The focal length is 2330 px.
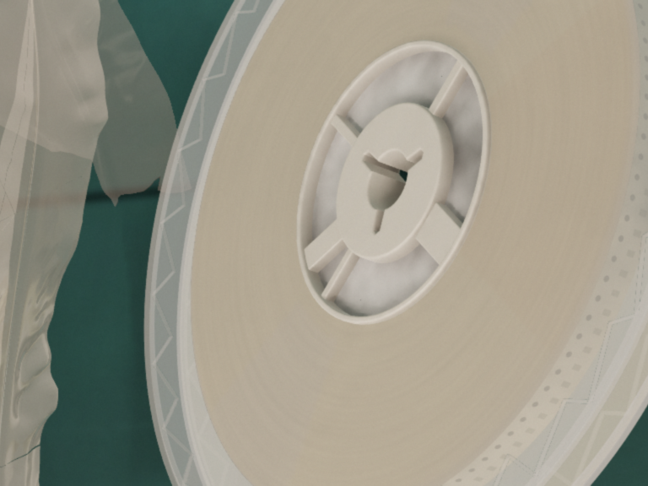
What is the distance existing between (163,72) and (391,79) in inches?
4.34

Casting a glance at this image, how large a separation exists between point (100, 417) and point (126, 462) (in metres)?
0.014

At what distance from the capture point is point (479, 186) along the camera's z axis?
46.7 centimetres

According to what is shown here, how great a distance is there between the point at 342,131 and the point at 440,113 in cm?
3.1

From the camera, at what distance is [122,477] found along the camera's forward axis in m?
0.581

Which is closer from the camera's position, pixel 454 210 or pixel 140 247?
pixel 454 210

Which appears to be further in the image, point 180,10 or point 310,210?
point 180,10

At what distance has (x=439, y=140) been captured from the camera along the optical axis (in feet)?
1.580

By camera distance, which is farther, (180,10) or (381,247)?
(180,10)

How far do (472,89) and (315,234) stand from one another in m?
0.054

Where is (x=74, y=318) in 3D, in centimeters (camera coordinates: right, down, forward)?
(-6.4, 1.9, 59.6)

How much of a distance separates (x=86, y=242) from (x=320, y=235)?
0.110m

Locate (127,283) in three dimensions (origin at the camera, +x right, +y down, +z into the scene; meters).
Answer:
(-0.050, 0.010, 0.592)

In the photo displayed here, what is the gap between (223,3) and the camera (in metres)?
0.598

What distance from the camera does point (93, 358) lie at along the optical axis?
59.2 cm

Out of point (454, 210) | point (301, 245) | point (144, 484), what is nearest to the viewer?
point (454, 210)

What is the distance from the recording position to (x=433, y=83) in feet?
1.622

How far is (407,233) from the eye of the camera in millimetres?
482

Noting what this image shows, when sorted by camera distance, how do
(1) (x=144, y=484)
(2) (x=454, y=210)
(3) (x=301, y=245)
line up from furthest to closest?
(1) (x=144, y=484)
(3) (x=301, y=245)
(2) (x=454, y=210)

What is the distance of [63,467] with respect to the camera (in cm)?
58.9

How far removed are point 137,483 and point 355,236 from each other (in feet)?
0.381

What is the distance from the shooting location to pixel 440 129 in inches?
19.03

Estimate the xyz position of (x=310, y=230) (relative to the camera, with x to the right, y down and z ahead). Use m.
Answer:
(-0.003, -0.003, 0.515)
